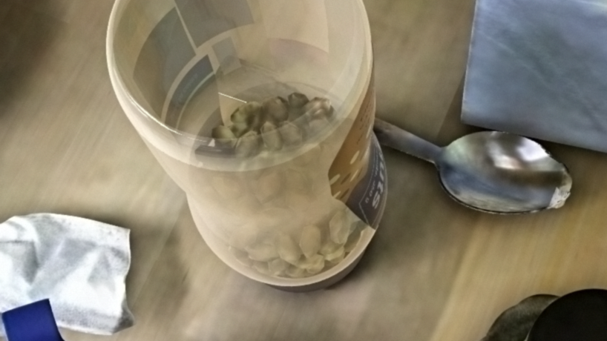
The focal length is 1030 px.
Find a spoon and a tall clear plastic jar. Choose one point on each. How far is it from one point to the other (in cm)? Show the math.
Spoon: at (509, 173), depth ≈ 48.9 cm
Tall clear plastic jar: at (220, 59), depth ≈ 30.7 cm
Offset across the image ≈ 11.5 cm
Depth offset = 48.9 - 30.7 = 18.2 cm
Straight-line distance = √(offset across the image² + depth offset²) = √(11.5² + 18.2²) = 21.5 cm
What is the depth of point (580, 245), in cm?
48.1
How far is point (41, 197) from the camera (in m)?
0.498
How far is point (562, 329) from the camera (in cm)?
34.7
